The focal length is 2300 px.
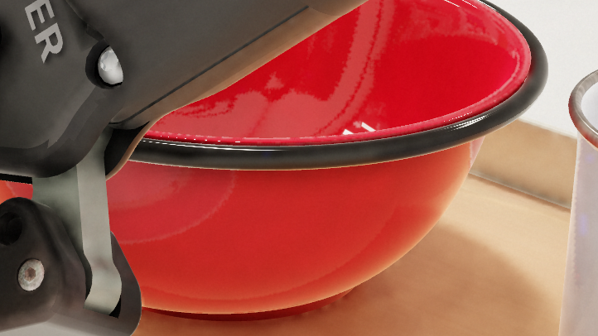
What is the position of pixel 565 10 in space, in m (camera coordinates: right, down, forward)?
(0.096, -0.057, 0.826)

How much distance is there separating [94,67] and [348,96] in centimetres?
22.2

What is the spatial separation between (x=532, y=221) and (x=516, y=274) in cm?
3.7

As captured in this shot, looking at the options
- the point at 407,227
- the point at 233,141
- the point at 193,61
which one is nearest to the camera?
the point at 193,61

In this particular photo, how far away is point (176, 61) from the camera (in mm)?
405

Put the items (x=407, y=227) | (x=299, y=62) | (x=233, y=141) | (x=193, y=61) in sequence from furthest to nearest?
1. (x=299, y=62)
2. (x=407, y=227)
3. (x=233, y=141)
4. (x=193, y=61)

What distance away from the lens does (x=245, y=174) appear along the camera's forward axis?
20.10 inches

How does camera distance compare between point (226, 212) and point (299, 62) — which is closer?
point (226, 212)

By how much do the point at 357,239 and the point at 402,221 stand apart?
0.044ft

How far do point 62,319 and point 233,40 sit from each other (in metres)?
0.057

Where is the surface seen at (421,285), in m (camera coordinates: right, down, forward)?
(0.031, 0.030, 0.586)

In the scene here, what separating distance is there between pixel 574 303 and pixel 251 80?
16.7 cm

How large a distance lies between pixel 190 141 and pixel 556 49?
0.306 m

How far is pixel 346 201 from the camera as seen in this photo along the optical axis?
0.523m

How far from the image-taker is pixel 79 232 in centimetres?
41.0

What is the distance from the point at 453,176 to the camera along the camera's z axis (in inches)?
21.56

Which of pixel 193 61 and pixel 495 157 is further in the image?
pixel 495 157

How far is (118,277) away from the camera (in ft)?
1.360

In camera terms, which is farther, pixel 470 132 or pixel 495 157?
pixel 495 157

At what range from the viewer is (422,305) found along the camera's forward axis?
575 millimetres

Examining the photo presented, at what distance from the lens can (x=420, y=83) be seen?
2.011 ft

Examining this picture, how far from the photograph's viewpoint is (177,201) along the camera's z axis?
51.5 cm

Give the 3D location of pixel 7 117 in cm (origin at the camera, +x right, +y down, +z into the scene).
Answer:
(-5.3, -0.9, 41.6)
